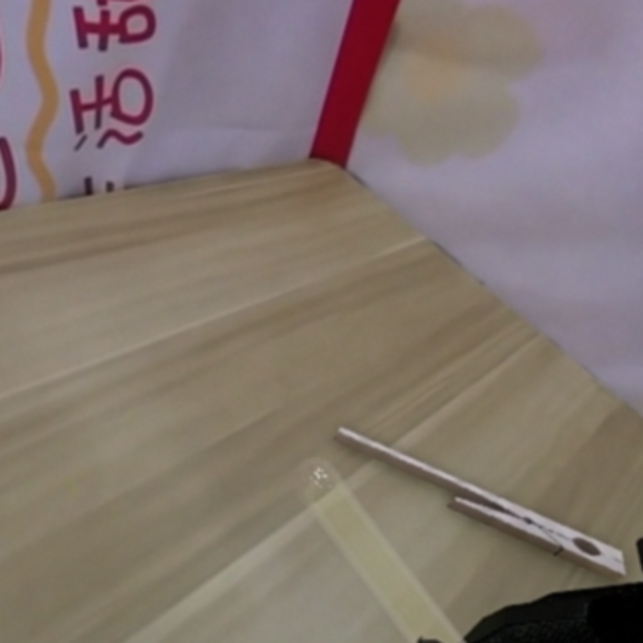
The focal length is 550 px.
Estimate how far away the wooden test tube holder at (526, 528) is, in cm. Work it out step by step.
Actual size ≈ 18.2 cm
Opposite edges: (333, 440), (625, 570)
Apparent size = √((625 − 333)² + (570 − 440)²) = 320 px
Depth = focal length × actual size / apparent size = 550 × 18.2 / 320 = 31.3 cm
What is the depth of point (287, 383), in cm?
35.9
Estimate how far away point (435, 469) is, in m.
0.344
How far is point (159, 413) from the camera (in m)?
0.315
